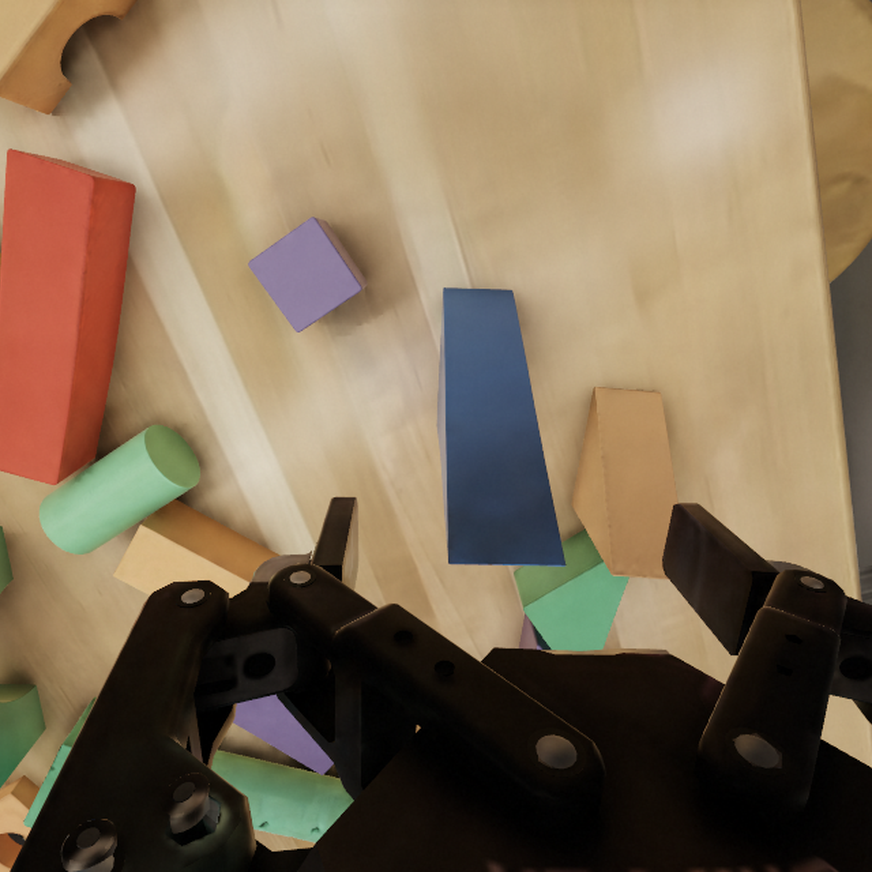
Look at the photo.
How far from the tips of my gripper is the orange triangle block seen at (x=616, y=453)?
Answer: The Euclidean distance from the gripper fingertips to the orange triangle block seen at (x=616, y=453) is 0.145 m.
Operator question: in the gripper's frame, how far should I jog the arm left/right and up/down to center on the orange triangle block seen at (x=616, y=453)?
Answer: To line the gripper up with the orange triangle block seen at (x=616, y=453) in its own frame, it should move 0.078 m right and 0.027 m down.
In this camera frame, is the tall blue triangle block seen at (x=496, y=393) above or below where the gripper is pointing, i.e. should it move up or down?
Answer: In the camera picture, the jaws need to travel toward the tall blue triangle block seen at (x=496, y=393) by going up.
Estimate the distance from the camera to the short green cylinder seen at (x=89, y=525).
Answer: Measured from the camera, the short green cylinder seen at (x=89, y=525) is 0.292 m away.
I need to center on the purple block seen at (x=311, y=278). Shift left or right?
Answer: To reach the purple block seen at (x=311, y=278), the hand has to go left.
